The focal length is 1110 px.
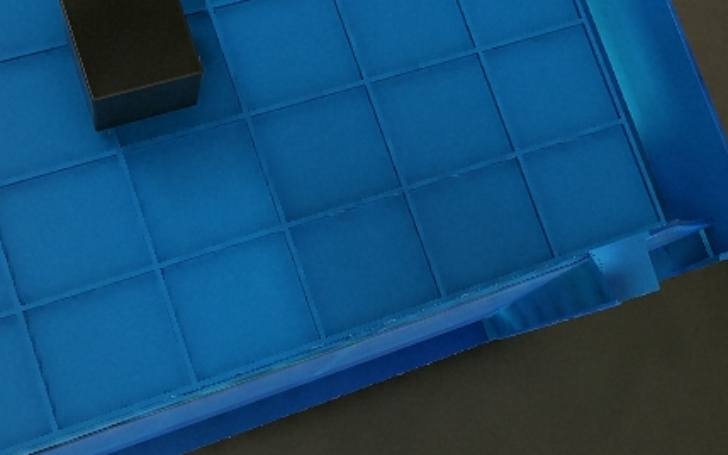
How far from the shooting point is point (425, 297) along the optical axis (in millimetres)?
382

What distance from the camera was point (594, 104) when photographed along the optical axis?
1.341 feet

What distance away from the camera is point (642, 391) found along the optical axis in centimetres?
55.0

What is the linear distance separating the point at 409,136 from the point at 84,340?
0.427ft

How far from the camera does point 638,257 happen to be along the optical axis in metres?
0.398

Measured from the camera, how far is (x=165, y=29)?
34.3 cm

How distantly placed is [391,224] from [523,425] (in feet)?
0.626

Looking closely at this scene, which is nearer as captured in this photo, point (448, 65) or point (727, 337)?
point (448, 65)

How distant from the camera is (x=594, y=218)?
15.75 inches

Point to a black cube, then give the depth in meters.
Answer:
(141,61), 0.340 meters

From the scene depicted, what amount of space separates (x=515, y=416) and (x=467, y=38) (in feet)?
0.689

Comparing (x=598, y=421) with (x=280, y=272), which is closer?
(x=280, y=272)

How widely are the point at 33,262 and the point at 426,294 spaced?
0.130 m

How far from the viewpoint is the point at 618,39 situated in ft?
1.607

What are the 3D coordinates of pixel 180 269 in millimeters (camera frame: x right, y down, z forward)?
(-60, 14, 367)

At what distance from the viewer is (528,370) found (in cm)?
54.0

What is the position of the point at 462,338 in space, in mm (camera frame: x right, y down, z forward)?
(46, 52, 522)

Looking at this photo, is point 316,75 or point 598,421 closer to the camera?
point 316,75
